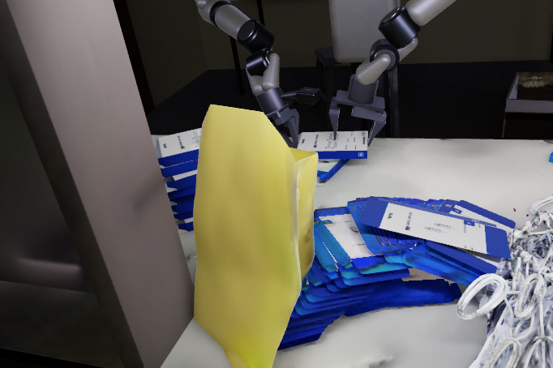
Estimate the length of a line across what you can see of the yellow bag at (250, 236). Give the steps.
True span ≈ 16.1 cm
Opposite edges: (194, 235), (313, 239)
Span in pixels = √((313 - 194)² + (239 - 235)²) = 119 px
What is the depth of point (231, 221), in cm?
64.0
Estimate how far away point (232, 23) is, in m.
1.133
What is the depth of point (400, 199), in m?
0.885
